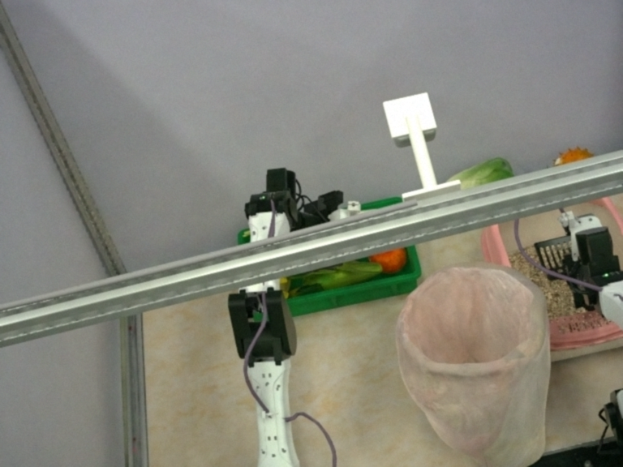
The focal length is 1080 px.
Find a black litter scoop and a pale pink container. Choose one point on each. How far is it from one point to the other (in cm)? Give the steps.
Black litter scoop: pixel (559, 240), depth ≈ 214.2 cm
Pale pink container: pixel (449, 323), depth ≈ 191.0 cm
Difference in the image plane ≈ 28.8 cm
Depth difference = 214.2 - 191.0 = 23.2 cm
Distance = sqrt(difference in the image plane^2 + depth difference^2) = sqrt(28.8^2 + 23.2^2) = 37.0 cm
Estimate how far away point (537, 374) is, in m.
1.797
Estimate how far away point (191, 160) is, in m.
2.280
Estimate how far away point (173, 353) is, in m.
2.234
